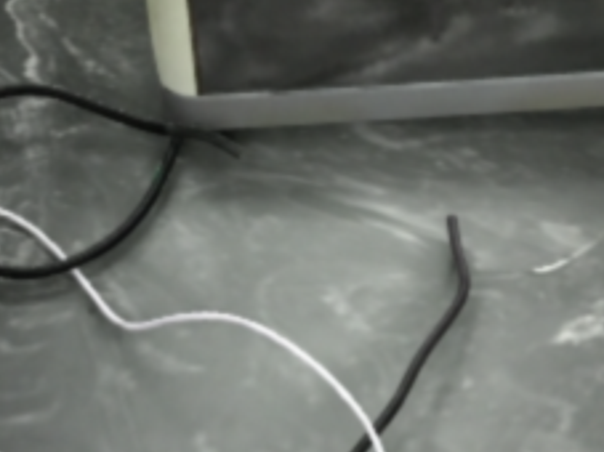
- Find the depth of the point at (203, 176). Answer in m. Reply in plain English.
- Around 1.66 meters.
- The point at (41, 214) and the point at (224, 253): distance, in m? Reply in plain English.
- The distance is about 0.10 meters.
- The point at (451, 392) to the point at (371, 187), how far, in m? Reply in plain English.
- I'd say 0.14 meters.
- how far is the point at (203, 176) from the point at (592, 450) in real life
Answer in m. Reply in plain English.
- They're about 0.26 meters apart.
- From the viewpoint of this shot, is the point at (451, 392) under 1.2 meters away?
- no
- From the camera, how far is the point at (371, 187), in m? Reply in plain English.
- Estimated at 1.64 meters.
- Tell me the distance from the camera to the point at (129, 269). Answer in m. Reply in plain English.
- I'd estimate 1.61 meters.
